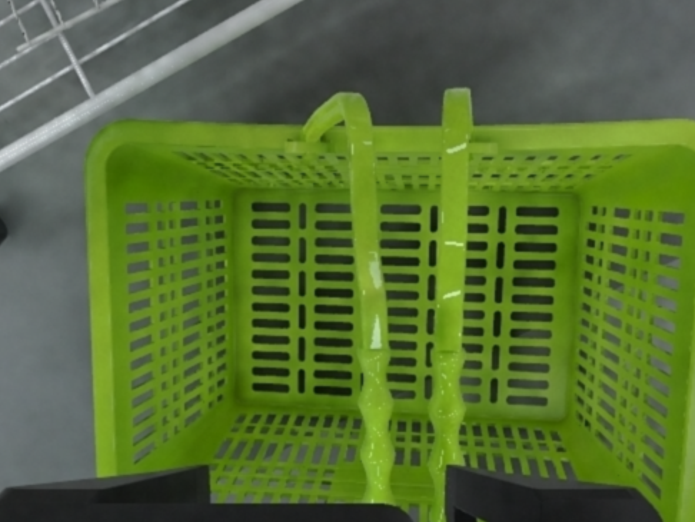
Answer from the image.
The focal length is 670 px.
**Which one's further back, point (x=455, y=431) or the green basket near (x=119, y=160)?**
green basket near (x=119, y=160)

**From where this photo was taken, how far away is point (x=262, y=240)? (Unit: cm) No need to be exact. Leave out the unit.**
56

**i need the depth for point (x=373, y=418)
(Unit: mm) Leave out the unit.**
226

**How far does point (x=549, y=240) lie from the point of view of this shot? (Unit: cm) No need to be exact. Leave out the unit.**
52

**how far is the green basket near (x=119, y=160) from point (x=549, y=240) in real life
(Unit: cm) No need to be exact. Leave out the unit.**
32

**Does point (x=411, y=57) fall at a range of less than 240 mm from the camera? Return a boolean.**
false

